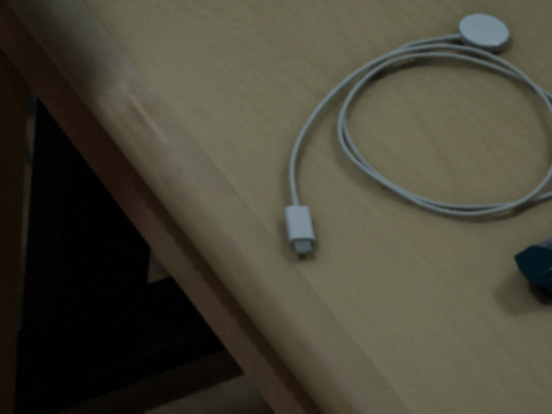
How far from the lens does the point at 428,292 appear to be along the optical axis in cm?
141.3

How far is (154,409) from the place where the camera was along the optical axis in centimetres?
239.5

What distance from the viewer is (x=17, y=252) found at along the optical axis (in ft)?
6.122

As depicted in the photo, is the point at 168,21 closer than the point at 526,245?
No

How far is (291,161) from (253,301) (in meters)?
0.089

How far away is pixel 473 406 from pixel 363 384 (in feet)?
0.171

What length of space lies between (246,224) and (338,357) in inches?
3.84

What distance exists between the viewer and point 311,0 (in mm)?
1572

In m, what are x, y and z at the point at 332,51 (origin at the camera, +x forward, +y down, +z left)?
(1.542, -0.083, -0.030)

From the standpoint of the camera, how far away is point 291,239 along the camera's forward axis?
4.661ft

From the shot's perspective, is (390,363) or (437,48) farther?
(437,48)

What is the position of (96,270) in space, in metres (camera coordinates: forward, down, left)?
(2.234, 0.049, 0.138)

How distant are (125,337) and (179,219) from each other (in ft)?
2.826

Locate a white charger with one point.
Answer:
(477,32)

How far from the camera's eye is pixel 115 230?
7.269 ft

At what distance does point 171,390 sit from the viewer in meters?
2.413

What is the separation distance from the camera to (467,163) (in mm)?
1486

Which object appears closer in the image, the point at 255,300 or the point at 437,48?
the point at 255,300
